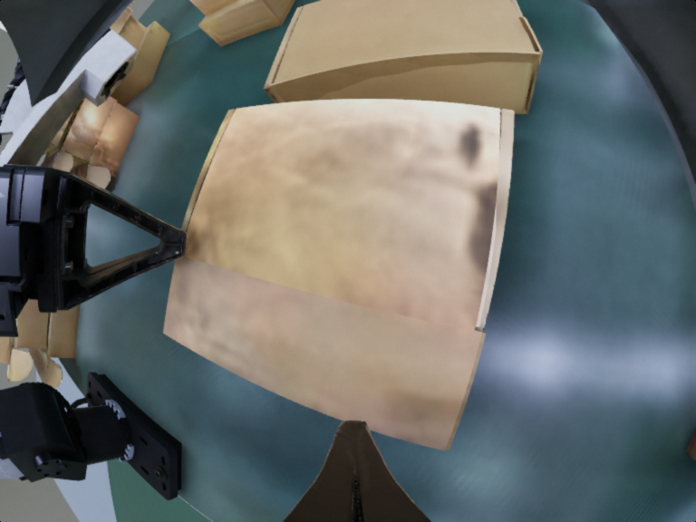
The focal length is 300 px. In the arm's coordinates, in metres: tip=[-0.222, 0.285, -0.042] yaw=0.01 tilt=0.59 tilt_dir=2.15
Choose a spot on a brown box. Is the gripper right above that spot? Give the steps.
Brown box: at (349, 256)
Where the gripper would land: (379, 406)
Gap right in the picture ≈ -0.012 m
Gap up in the picture ≈ 0.066 m
Picture right, in the arm's axes = (cos(yaw), sin(yaw)) = (cos(0.01), sin(0.01)) = (1.000, 0.010)
Picture up, in the arm's axes = (-sin(yaw), cos(yaw)) = (-0.010, 1.000)
Move = gap right · picture right + gap up · picture up = -0.012 · (1.000, 0.010) + 0.066 · (-0.010, 1.000) = (-0.013, 0.066) m
Goal = tip + move = (-0.222, 0.285) + (-0.013, 0.066) = (-0.235, 0.351) m
Distance to move = √((-0.013)² + 0.066²) = 0.067 m
Lined up (within 0.02 m)? 0.067 ≥ 0.02, so no
